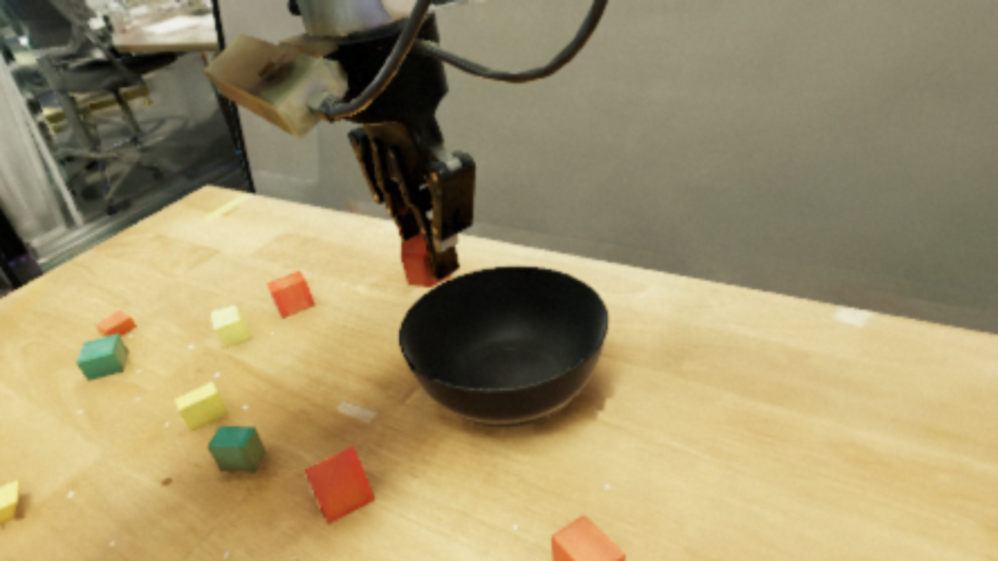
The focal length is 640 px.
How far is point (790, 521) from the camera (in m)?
0.413
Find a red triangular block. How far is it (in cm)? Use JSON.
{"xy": [339, 485], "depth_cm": 47.5}
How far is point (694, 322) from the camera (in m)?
0.585
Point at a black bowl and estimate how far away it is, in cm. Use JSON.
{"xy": [559, 324], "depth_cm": 58.0}
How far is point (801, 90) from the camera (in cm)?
72.8
